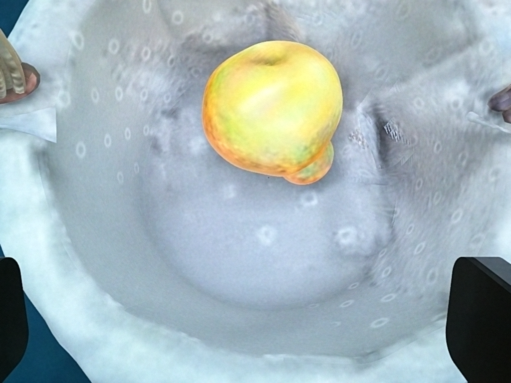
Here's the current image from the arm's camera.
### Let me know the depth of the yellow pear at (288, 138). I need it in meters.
0.202

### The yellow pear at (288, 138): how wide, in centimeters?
7.0

